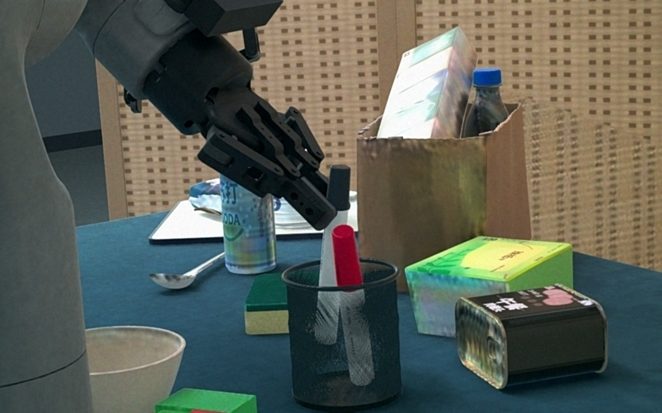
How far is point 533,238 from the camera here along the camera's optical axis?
7.476 feet

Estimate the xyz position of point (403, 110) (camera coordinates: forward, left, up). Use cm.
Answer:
(145.3, -7.3, 9.7)

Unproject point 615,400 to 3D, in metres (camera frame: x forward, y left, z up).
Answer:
(1.055, -0.209, -0.143)

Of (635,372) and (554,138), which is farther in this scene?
(554,138)

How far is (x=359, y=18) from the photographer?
2330mm

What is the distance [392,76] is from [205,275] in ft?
3.033

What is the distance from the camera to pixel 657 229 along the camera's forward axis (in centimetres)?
217.9

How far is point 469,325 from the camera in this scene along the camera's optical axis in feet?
3.737

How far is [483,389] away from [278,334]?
237 mm

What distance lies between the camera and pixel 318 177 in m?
1.080

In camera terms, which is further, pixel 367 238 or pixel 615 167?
pixel 615 167

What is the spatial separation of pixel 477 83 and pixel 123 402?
2.055 feet

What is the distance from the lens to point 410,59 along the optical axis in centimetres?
155.9

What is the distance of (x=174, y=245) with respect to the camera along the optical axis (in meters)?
1.632

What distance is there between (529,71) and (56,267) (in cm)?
160.2

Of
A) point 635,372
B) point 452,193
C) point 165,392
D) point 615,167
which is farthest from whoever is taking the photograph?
point 615,167

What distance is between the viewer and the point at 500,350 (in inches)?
42.50

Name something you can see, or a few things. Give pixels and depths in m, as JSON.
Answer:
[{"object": "black tin can", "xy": [541, 329], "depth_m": 1.082}, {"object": "black pen holder", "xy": [328, 393], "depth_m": 1.061}]
